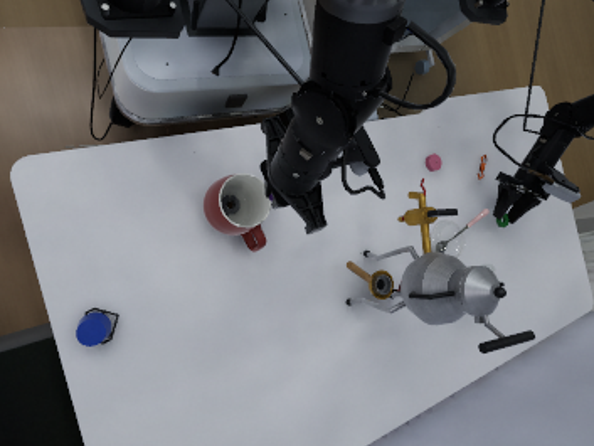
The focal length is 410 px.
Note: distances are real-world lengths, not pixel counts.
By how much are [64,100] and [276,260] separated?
974 mm

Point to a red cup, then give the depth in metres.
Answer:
(246, 197), 0.679 metres

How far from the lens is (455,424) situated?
76.6cm

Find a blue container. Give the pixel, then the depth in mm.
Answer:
(91, 332), 535 mm

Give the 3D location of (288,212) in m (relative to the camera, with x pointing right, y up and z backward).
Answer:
(-0.015, 0.018, -0.718)

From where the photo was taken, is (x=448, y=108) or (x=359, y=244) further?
(x=448, y=108)

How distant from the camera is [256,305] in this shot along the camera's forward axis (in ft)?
2.22

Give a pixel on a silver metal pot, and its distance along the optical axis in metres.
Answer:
(443, 292), 0.566 metres

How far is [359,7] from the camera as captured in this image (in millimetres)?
242

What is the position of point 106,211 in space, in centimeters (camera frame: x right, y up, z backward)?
(-27.6, 1.7, -58.8)

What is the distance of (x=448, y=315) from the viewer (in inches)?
22.74

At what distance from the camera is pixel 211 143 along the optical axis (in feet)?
2.19

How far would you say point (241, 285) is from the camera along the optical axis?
66.7 cm

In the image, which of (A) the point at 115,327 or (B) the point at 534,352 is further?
(B) the point at 534,352

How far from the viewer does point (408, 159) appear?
85.3 cm

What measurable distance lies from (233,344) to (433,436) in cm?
41.6

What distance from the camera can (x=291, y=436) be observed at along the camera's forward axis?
0.68 m

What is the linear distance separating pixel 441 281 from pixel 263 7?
0.81 m

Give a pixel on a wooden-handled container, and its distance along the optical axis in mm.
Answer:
(354,266), 696 mm

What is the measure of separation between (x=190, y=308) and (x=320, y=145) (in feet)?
1.27

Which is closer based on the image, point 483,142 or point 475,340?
point 475,340
